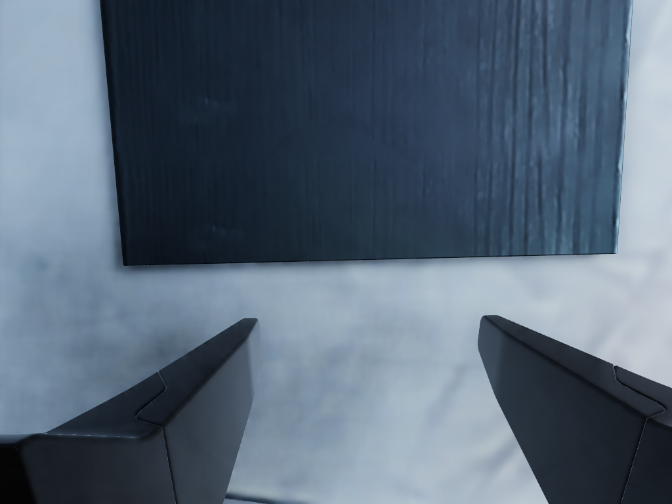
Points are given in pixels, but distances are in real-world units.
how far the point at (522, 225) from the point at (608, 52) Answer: 5.6 centimeters
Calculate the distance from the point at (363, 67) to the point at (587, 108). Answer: 6.9 centimeters
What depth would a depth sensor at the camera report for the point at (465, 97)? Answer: 12.1 centimeters
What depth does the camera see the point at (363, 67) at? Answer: 11.9 centimeters
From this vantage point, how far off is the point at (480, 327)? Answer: 10.8 centimeters
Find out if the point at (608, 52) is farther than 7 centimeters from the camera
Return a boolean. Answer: True
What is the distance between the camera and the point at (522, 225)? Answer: 12.6 centimeters
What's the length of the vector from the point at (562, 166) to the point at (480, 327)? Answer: 5.8 centimeters
